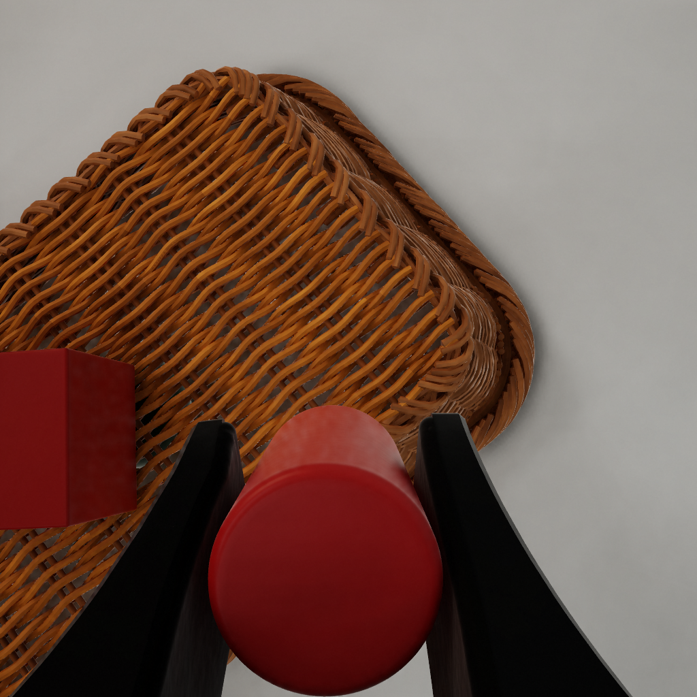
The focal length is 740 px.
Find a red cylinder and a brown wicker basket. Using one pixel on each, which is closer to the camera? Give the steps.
Red cylinder: pixel (348, 529), depth ≈ 8.3 cm
Brown wicker basket: pixel (478, 345), depth ≈ 24.9 cm
Compare the depths: 8.3 < 24.9
Answer: red cylinder
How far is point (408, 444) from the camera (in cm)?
25.1
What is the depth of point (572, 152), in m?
0.305
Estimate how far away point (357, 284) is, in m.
0.240
